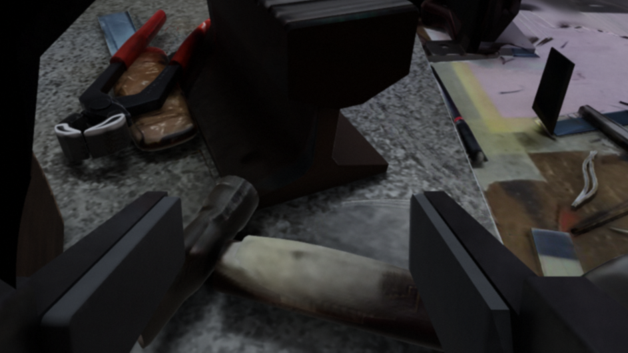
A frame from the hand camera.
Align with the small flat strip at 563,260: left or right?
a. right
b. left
a. right
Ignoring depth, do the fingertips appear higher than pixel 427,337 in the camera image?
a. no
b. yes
b. yes
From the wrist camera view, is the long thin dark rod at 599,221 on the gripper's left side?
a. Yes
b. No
b. No
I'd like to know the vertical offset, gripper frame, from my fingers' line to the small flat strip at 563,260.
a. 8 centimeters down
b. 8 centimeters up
a. 8 centimeters down
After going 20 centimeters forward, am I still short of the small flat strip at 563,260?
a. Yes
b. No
b. No
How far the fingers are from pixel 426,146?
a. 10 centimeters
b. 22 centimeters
b. 22 centimeters
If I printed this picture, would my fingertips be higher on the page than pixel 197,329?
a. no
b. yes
b. yes
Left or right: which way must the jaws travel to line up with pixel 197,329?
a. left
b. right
a. left
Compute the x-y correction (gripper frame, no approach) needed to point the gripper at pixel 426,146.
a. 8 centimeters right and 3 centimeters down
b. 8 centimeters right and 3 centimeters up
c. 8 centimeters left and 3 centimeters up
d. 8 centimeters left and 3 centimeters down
a. 8 centimeters right and 3 centimeters down
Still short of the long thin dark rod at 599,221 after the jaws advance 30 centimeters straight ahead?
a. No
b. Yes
a. No
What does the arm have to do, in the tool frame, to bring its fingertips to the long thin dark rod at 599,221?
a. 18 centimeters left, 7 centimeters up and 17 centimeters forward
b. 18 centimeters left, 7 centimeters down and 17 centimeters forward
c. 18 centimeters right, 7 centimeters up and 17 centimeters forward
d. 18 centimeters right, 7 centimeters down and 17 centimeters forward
d. 18 centimeters right, 7 centimeters down and 17 centimeters forward
